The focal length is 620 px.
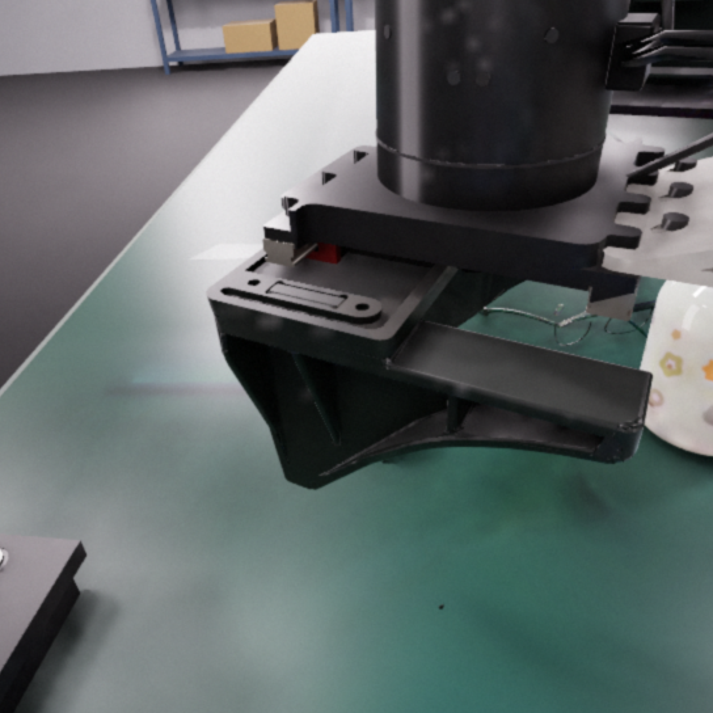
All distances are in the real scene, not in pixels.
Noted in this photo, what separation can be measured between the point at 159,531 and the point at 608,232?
0.275 m

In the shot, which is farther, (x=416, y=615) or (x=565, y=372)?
(x=416, y=615)

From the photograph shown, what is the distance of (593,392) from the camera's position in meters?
0.124

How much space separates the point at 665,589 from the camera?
284 mm

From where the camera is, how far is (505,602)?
0.282 meters

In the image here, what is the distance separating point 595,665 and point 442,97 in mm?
234

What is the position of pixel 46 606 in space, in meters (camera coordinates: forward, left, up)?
(0.265, 0.133, -0.107)

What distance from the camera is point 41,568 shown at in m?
0.277

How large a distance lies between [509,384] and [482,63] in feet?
0.215

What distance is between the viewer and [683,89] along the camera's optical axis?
99.8cm

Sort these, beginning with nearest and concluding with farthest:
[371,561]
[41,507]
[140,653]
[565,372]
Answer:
[565,372], [140,653], [371,561], [41,507]

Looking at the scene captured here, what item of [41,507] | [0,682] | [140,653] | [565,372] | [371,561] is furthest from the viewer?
[41,507]

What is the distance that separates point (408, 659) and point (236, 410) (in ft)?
0.640

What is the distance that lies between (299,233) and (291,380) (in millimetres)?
47

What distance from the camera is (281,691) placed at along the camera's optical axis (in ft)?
0.834

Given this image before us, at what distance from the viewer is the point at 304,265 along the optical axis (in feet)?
0.538

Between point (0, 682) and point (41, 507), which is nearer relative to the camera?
point (0, 682)

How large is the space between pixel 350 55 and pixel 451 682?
1.604 meters

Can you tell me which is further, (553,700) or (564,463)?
(564,463)

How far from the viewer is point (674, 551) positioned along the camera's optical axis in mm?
300

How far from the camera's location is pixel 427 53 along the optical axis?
128 millimetres

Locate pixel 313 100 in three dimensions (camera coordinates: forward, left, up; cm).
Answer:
(116.2, 8.1, 48.8)

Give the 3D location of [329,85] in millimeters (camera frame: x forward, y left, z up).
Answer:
(1267, 56, 562)
